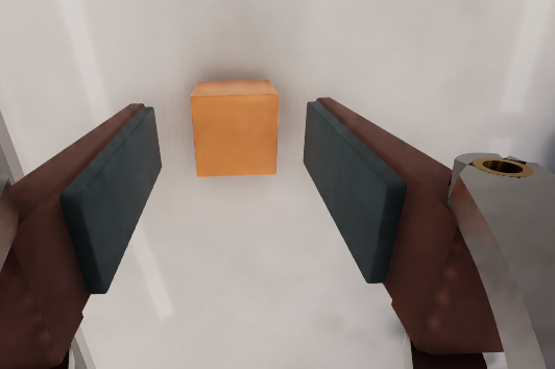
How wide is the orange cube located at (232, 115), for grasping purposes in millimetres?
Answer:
27
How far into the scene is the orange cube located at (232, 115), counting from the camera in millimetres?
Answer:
110
